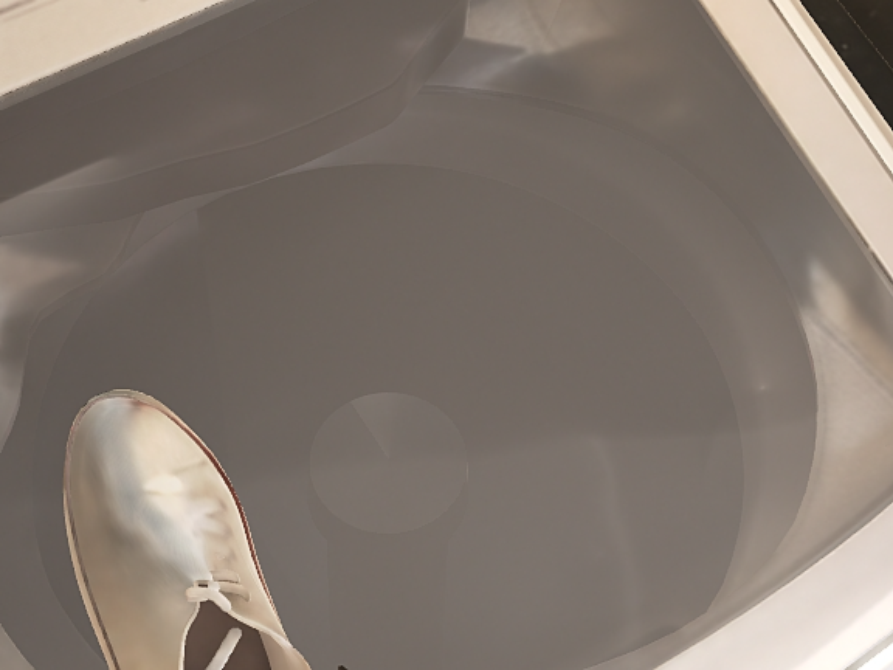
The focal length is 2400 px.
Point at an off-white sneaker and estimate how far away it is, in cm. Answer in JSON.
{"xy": [191, 556], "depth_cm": 101.5}
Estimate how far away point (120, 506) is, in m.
1.034
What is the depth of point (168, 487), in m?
1.038
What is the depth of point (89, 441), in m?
1.051
